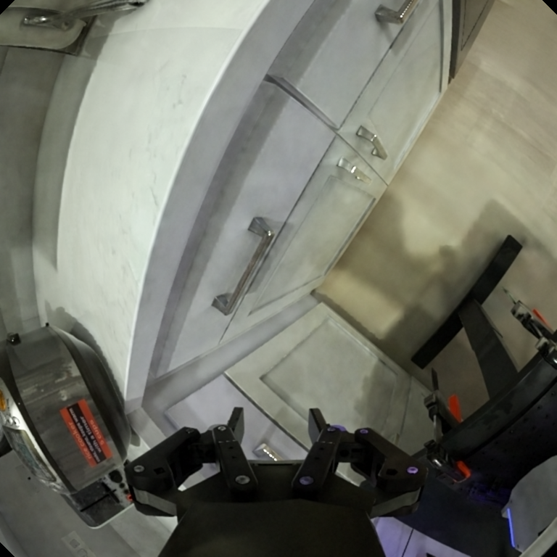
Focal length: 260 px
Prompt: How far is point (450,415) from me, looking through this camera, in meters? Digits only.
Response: 0.332

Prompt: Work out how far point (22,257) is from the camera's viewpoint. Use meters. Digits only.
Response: 0.546

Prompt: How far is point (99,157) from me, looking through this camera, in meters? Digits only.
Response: 0.214

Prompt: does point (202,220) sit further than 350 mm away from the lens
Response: no

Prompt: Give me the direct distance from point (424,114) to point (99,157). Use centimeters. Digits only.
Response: 85.7

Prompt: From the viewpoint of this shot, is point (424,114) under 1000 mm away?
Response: yes

